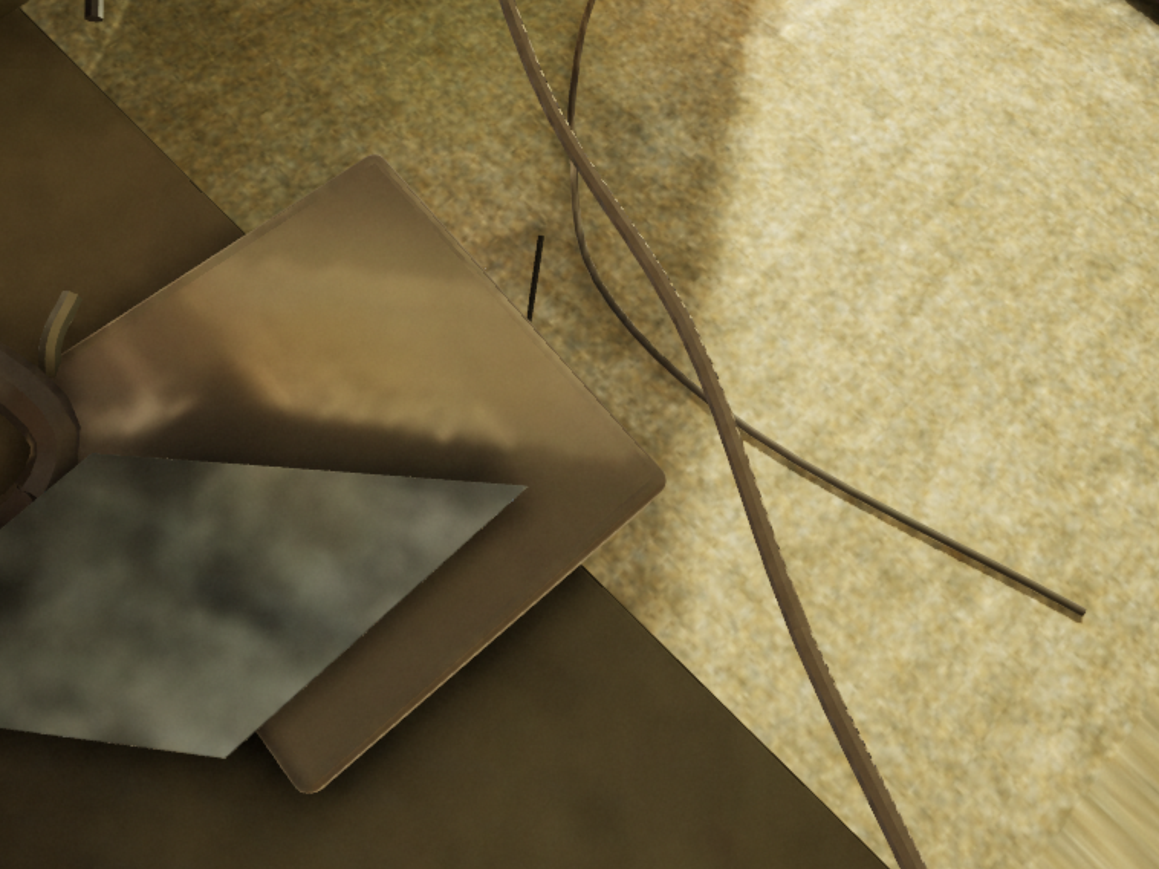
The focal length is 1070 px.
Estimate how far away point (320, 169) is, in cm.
127.0
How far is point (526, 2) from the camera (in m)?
1.389
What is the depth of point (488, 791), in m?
0.271
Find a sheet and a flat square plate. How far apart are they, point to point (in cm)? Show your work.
Sheet: at (256, 598), depth ≈ 25.9 cm
Flat square plate: at (193, 372), depth ≈ 28.2 cm
Difference in the image plane ≈ 5.8 cm
Depth difference = 28.2 - 25.9 = 2.3 cm
Straight-line distance = sqrt(difference in the image plane^2 + depth difference^2) = sqrt(5.8^2 + 2.3^2) = 6.2 cm
